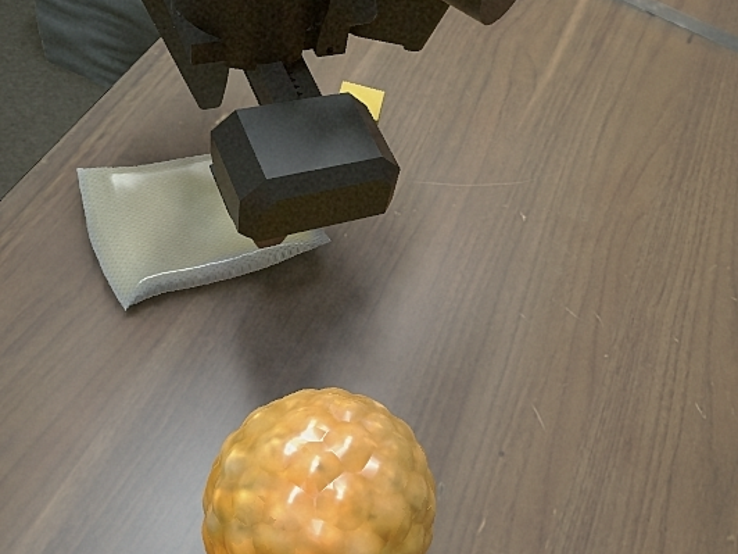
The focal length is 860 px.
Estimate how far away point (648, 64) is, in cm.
60.2
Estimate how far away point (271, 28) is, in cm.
31.8
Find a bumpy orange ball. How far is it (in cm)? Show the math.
Location: (307, 489)
Edges: (204, 510), (435, 510)
Apparent size = 435 − 204 = 231 px
Real size ≈ 7.8 cm
Distance from the camera = focal length × real size ÷ apparent size = 860 × 7.8 ÷ 231 = 29.0 cm
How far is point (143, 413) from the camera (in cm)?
37.9
